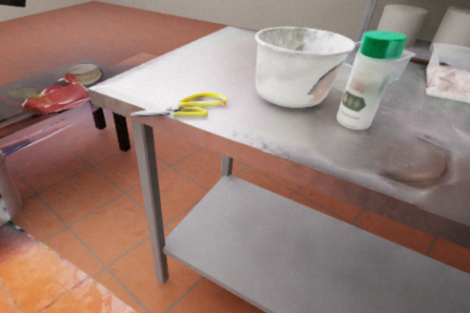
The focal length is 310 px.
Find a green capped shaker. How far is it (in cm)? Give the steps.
Location: (366, 96)
Opposite edges: (352, 128), (376, 58)
Size in the image = √((376 − 352)² + (128 − 58)²) = 74 px
Physical size ≈ 11.9 cm
Distance = focal length × physical size ÷ size in the image = 310 × 11.9 ÷ 74 = 49.9 cm
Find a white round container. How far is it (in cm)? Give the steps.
Location: (303, 57)
Opposite edges: (256, 67), (341, 67)
Size in the image = 341 − 256 = 85 px
Physical size ≈ 15.3 cm
Distance = focal length × physical size ÷ size in the image = 310 × 15.3 ÷ 85 = 55.8 cm
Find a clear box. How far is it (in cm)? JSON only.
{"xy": [439, 77], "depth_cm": 63.2}
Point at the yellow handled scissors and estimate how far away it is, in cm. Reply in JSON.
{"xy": [195, 112], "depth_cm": 56.2}
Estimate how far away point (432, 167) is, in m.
0.472
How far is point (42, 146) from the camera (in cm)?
178.9
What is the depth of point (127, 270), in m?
1.189
